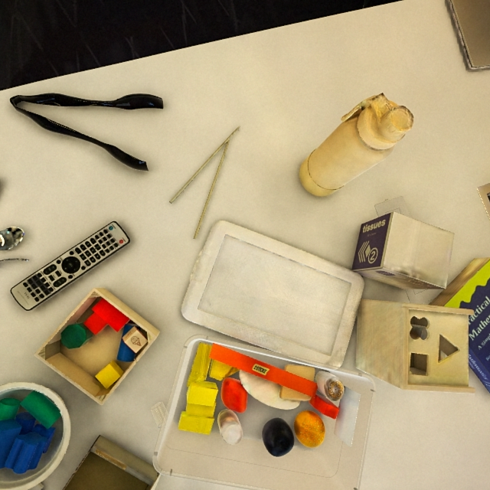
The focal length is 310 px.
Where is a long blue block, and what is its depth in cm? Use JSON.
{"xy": [3, 438], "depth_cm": 46.2}
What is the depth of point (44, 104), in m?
0.595
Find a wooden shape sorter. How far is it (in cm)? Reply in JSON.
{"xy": [380, 344], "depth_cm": 57.5}
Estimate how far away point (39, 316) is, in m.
0.549
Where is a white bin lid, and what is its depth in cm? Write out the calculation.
Location: (250, 276)
Opposite edges: (194, 266), (353, 324)
Span in pixels = √((353 - 194)² + (324 - 266)²) = 169 px
Physical span ≈ 34.3 cm
Distance = focal length · physical span / span in pixels = 310 · 34.3 / 169 = 62.9 cm
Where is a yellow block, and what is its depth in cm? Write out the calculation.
Location: (195, 391)
Opposite edges: (187, 390), (216, 394)
Span in pixels = √((216 - 187)² + (394 - 390)²) = 29 px
Physical span ≈ 5.1 cm
Distance = focal length · physical span / span in pixels = 310 · 5.1 / 29 = 54.5 cm
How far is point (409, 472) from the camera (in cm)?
63.7
